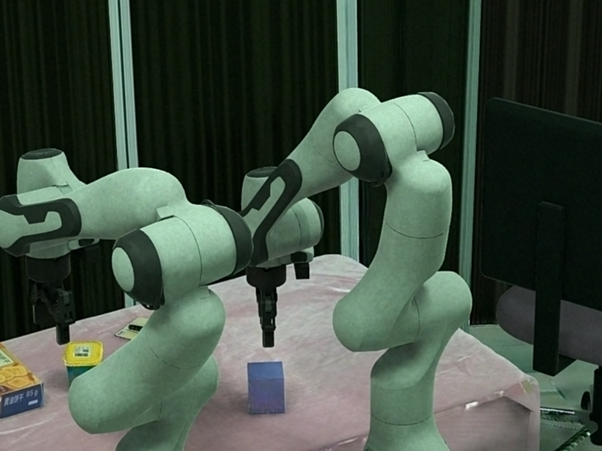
The blue cube near x=264, y=402 has a depth from the camera of 3.99 m.
The orange biscuit box near x=2, y=391 has a depth from the camera of 3.98 m.
Pixel x=10, y=438 has a depth from the camera of 3.93 m.
Pixel x=354, y=309 has a depth from the camera of 3.53 m.
